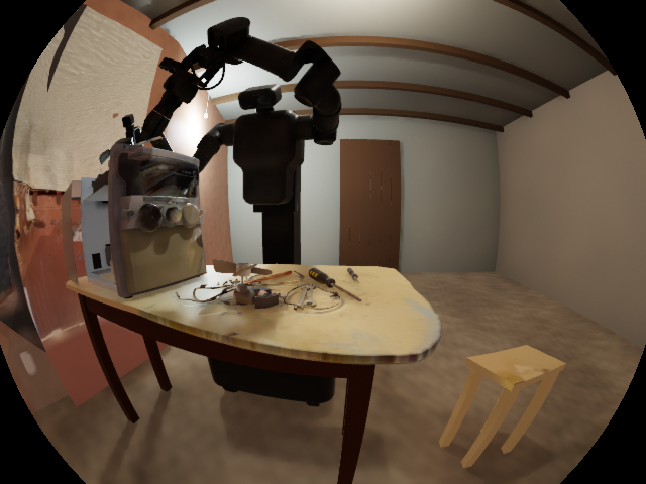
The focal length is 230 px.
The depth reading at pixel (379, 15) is 1.10 meters.
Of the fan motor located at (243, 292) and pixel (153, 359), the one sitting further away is pixel (153, 359).
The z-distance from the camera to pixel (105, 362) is 0.51 meters.
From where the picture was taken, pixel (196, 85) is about 0.43 meters away.
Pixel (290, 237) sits 1.03 meters from the camera.
